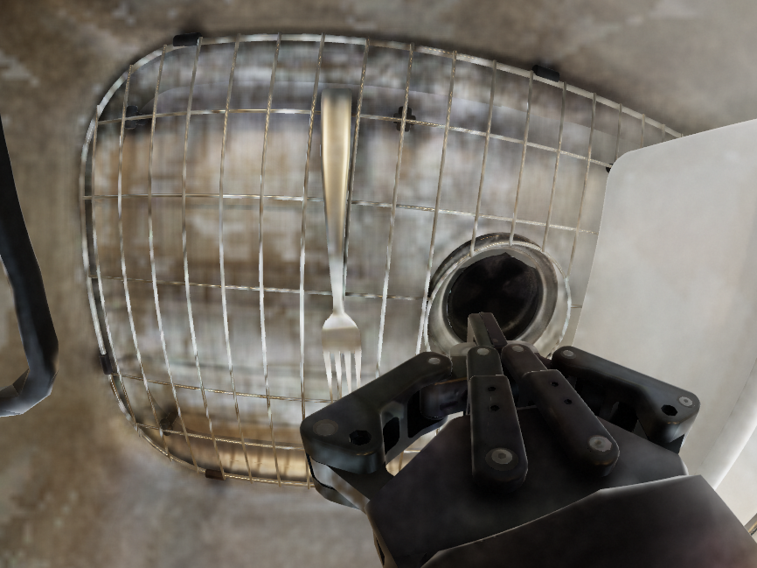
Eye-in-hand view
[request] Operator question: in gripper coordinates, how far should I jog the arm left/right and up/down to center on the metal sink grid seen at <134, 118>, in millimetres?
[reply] left: 216, up: 127
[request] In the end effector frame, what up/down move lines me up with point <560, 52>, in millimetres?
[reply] up: 157
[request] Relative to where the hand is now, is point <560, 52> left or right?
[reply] right
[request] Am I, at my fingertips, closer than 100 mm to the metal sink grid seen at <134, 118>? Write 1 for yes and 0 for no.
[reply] 0
